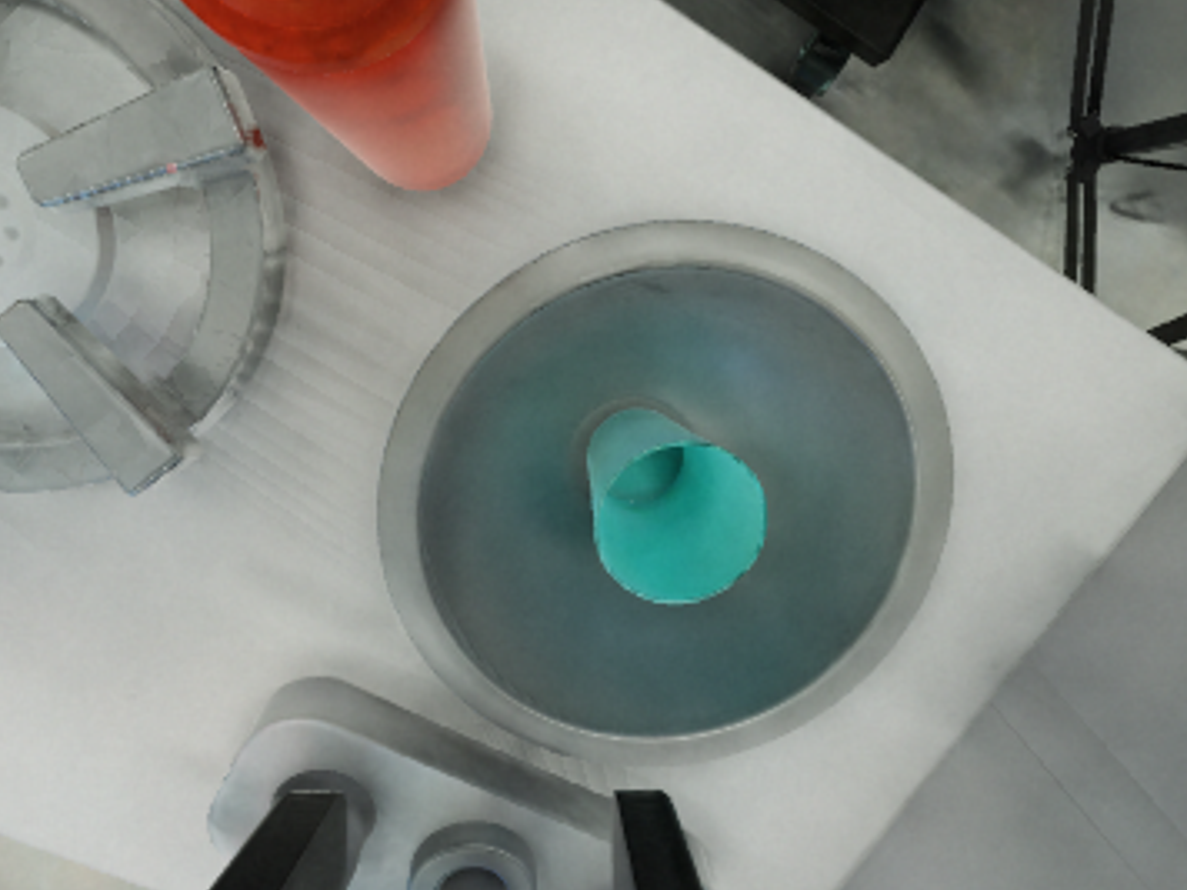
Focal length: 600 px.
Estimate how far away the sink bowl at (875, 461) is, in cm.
17.0
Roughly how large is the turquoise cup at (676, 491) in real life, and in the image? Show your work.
True size ≈ 5.2 cm
Edges: (676, 423), (676, 602)
Size in pixels = 602 − 423 = 179 px
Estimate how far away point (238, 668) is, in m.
0.179
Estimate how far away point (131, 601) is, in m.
0.173
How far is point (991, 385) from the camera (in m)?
0.170
